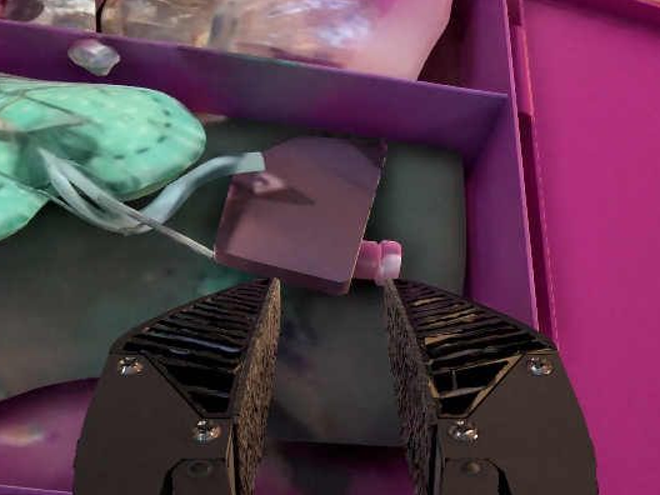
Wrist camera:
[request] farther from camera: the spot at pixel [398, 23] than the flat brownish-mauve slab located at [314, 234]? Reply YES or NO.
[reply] YES
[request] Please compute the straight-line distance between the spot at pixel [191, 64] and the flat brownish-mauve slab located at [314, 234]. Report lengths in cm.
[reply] About 6.8 cm.
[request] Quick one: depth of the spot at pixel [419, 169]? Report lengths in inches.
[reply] The camera is 10.6 in from the spot at pixel [419, 169].
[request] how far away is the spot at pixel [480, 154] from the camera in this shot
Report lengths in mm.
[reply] Around 278 mm.
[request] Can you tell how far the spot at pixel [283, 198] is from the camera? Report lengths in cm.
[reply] 23.6 cm from the camera.
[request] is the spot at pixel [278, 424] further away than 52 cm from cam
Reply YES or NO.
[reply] NO
